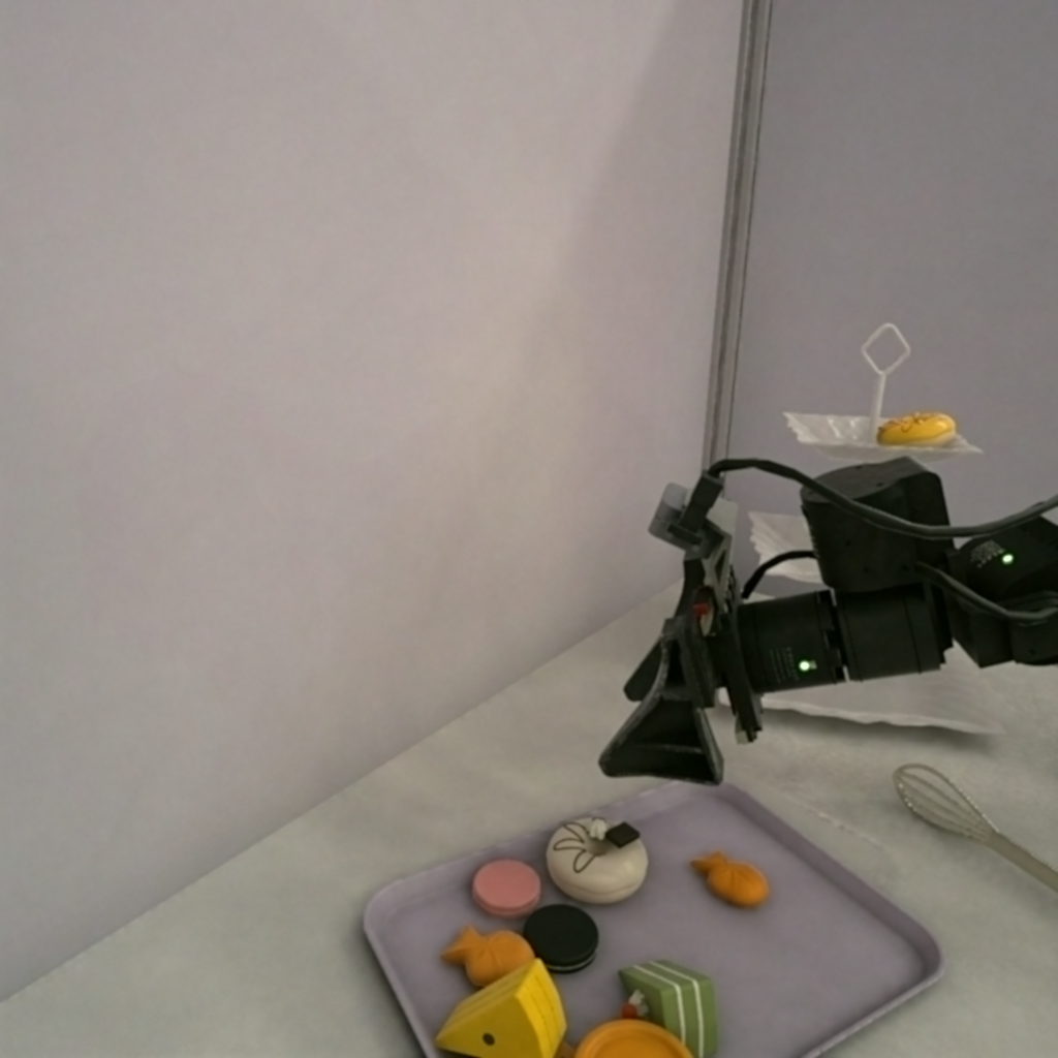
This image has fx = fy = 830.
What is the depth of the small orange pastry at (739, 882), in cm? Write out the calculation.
Actual span ≈ 5.4 cm
Opposite edges: (692, 859), (766, 896)
Span in the image = √((766 - 692)² + (896 - 859)²) = 83 px
Depth = focal length × actual span / span in the image = 830 × 5.4 / 83 = 54.0 cm
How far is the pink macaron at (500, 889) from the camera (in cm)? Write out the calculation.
Actual span ≈ 4.4 cm
Opposite edges: (473, 889), (540, 889)
Span in the image = 540 - 473 = 67 px
Depth = focal length × actual span / span in the image = 830 × 4.4 / 67 = 54.5 cm
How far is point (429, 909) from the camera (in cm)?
54.0
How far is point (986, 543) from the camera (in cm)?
49.0
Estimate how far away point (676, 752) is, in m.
0.508
